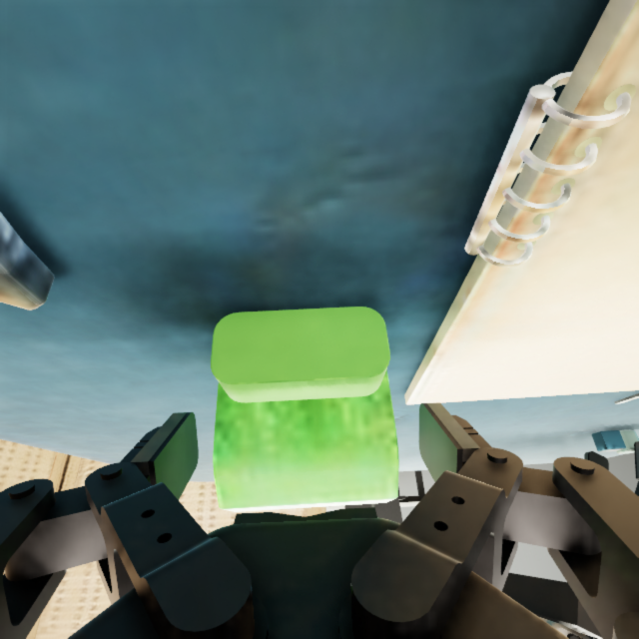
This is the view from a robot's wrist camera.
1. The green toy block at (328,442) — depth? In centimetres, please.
The green toy block at (328,442) sits about 12.7 cm away.
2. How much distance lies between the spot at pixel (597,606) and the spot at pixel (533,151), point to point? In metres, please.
Estimated: 0.094 m.
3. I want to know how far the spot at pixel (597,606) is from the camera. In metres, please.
Approximately 0.078 m.
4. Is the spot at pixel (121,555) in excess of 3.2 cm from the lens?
yes
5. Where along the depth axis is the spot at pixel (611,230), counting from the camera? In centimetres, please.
Approximately 9.0 cm.
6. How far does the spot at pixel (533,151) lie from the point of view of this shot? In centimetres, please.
Depth: 7.5 cm.
